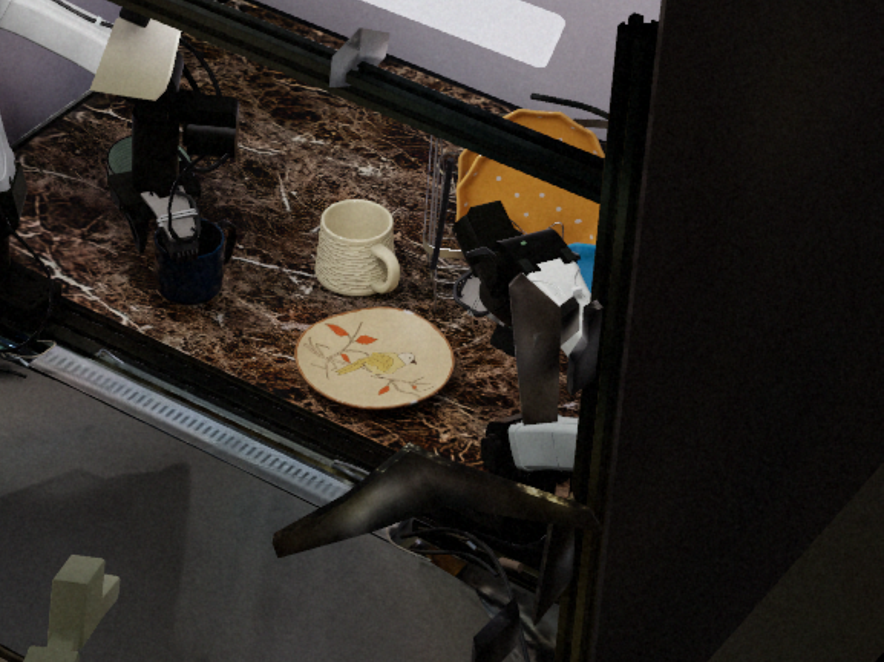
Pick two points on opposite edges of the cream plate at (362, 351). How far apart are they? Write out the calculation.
Actual size ~ 19.6 cm
Edge pixels: (294, 357), (454, 357)
Size in the image = 454 - 294 = 160 px
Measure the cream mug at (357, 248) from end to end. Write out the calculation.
Actual size ~ 12.6 cm
Edge pixels: (357, 199), (357, 295)
Size in the image = 295 - 199 = 96 px
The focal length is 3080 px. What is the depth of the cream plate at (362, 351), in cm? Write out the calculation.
Depth = focal length * actual size / size in the image = 3080 * 19.6 / 160 = 377.3 cm
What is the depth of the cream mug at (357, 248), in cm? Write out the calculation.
Depth = focal length * actual size / size in the image = 3080 * 12.6 / 96 = 404.2 cm
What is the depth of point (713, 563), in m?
3.409
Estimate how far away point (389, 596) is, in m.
3.453
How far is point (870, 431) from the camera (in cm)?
372.4
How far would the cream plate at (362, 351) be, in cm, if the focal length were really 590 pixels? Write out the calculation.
Depth = focal length * actual size / size in the image = 590 * 19.6 / 160 = 72.3 cm
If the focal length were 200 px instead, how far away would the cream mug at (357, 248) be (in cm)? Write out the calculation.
Depth = focal length * actual size / size in the image = 200 * 12.6 / 96 = 26.2 cm
